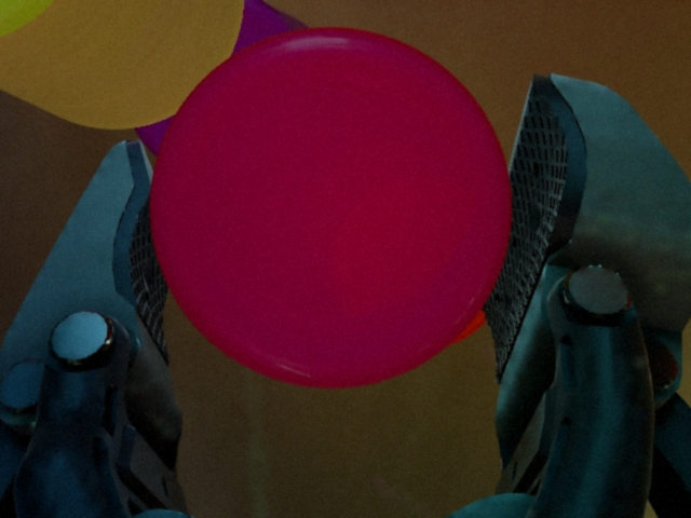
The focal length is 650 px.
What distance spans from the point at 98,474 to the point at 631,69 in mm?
268

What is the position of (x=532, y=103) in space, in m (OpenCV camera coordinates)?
(0.027, -0.022, 0.093)

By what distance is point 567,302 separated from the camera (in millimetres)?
77

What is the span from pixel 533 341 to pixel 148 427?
5.8 centimetres

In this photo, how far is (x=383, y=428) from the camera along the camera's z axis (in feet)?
0.970

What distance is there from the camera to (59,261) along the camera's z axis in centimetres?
9.9

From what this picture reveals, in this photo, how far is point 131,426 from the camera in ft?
0.273

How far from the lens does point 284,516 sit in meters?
0.303

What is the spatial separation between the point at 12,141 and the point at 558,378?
0.870ft

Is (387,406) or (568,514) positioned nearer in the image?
(568,514)

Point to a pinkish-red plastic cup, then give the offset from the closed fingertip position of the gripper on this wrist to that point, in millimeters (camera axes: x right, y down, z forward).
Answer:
(325,159), offset (0, 10, -32)

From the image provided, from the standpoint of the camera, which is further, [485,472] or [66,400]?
[485,472]

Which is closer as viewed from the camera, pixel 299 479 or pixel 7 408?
pixel 7 408

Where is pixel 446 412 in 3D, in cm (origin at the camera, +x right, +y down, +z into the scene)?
(4.6, 7.0, 29.5)

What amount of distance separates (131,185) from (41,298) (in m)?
0.023

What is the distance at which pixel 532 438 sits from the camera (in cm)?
7.9

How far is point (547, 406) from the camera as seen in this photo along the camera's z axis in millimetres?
74

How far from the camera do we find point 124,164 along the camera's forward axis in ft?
0.361
